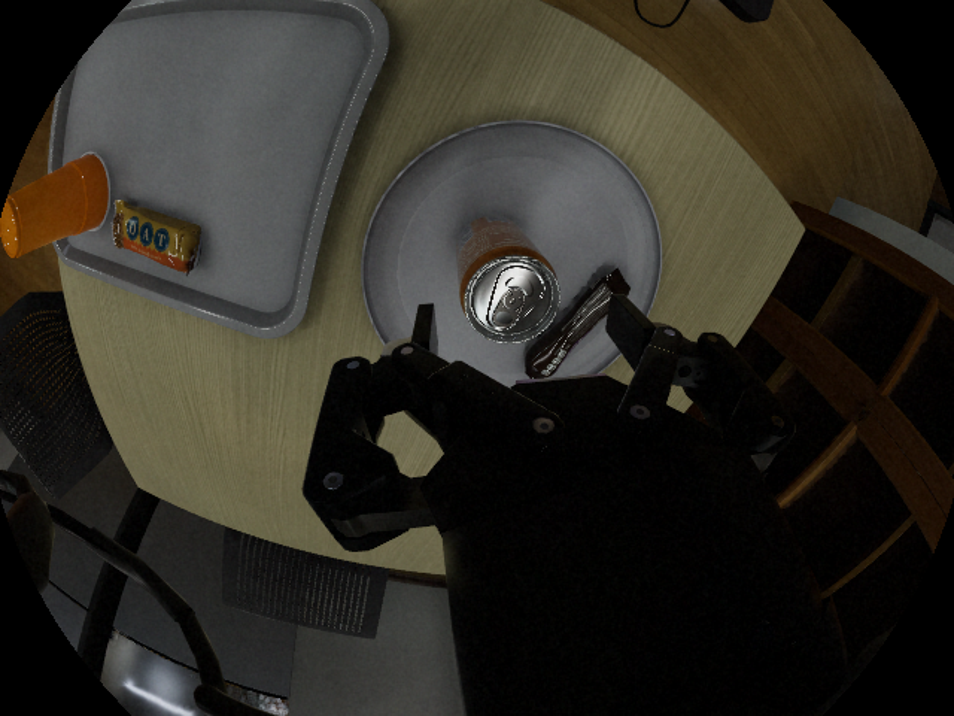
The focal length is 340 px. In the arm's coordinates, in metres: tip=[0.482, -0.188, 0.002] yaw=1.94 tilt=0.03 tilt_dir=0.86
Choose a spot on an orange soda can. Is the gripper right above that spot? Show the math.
Orange soda can: at (520, 293)
Going straight down, the gripper lands at: (515, 292)
Error right in the picture ~ 0.003 m
Error up in the picture ~ 0.000 m
Picture right, in the arm's axes = (cos(yaw), sin(yaw)) = (cos(1.94), sin(1.94)) = (-0.361, 0.933)
Picture up, in the arm's axes = (-sin(yaw), cos(yaw)) = (-0.933, -0.361)
Move = error right * picture right + error up * picture up = 0.003 * (-0.361, 0.933) + 0.000 * (-0.933, -0.361) = (-0.001, 0.003) m
Goal = tip + move = (0.482, -0.188) + (-0.001, 0.003) = (0.481, -0.185) m
Length of the move = sqrt((-0.001)**2 + 0.003**2) = 0.003 m
Lined up (within 0.02 m)? 0.003 < 0.02, so yes
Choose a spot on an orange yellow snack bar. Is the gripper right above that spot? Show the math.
Orange yellow snack bar: at (185, 240)
Going straight down, the gripper lands at: (515, 292)
Error right in the picture ~ -0.266 m
Error up in the picture ~ 0.050 m
Picture right, in the arm's axes = (cos(yaw), sin(yaw)) = (cos(1.94), sin(1.94)) = (-0.361, 0.933)
Picture up, in the arm's axes = (-sin(yaw), cos(yaw)) = (-0.933, -0.361)
Move = error right * picture right + error up * picture up = -0.266 * (-0.361, 0.933) + 0.050 * (-0.933, -0.361) = (0.049, -0.266) m
Goal = tip + move = (0.482, -0.188) + (0.049, -0.266) = (0.531, -0.454) m
Length of the move = sqrt(0.049**2 + (-0.266)**2) = 0.270 m
Lined up (within 0.02 m)? 0.270 >= 0.02, so no
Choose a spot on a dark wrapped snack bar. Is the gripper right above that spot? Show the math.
Dark wrapped snack bar: at (544, 358)
Going straight down, the gripper lands at: (515, 292)
Error right in the picture ~ 0.044 m
Error up in the picture ~ -0.105 m
Picture right, in the arm's axes = (cos(yaw), sin(yaw)) = (cos(1.94), sin(1.94)) = (-0.361, 0.933)
Picture up, in the arm's axes = (-sin(yaw), cos(yaw)) = (-0.933, -0.361)
Move = error right * picture right + error up * picture up = 0.044 * (-0.361, 0.933) + (-0.105) * (-0.933, -0.361) = (0.082, 0.079) m
Goal = tip + move = (0.482, -0.188) + (0.082, 0.079) = (0.564, -0.109) m
Length of the move = sqrt(0.082**2 + 0.079**2) = 0.114 m
Lined up (within 0.02 m)? 0.114 >= 0.02, so no
